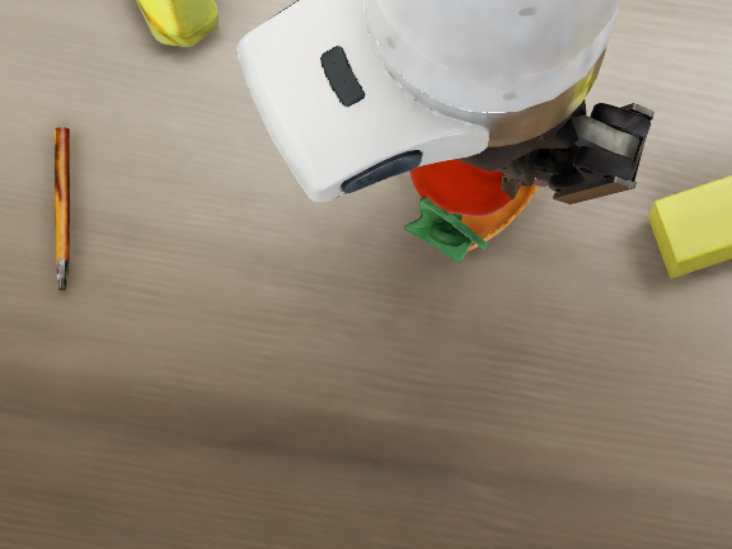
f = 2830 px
How far from the camera would you say the pencil at 64,207 is in centimetres? 123
depth from camera for point 113,33
(in centimetres) 126
Say how far point 642,514 is from point 182,259. (in centimetres) 23
i need the depth for point 207,93
(in centimetres) 125
How far is the pencil at 64,207 from point 207,93 in centimetres? 8
